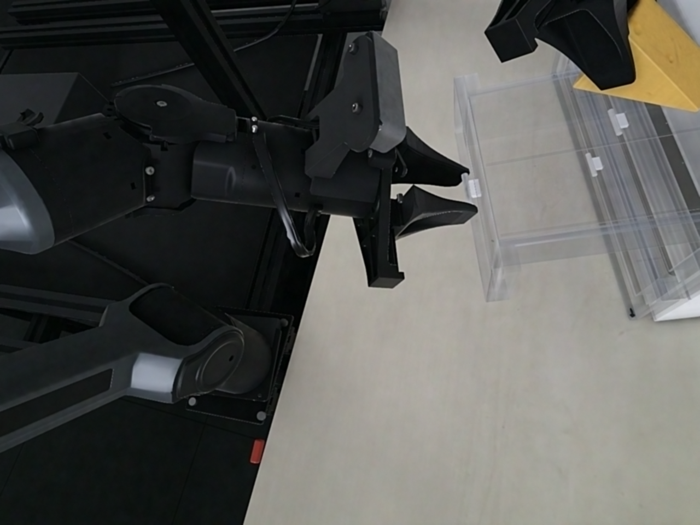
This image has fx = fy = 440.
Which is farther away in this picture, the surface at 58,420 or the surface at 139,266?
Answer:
the surface at 139,266
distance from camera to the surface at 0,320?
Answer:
~1605 mm
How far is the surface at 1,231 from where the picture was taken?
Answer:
~204 mm
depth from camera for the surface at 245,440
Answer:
~1249 mm
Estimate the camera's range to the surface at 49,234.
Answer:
~216 mm
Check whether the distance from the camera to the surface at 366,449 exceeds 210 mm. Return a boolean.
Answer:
true
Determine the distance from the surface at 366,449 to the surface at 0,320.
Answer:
~1726 mm
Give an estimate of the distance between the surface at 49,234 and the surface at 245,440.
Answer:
~1166 mm
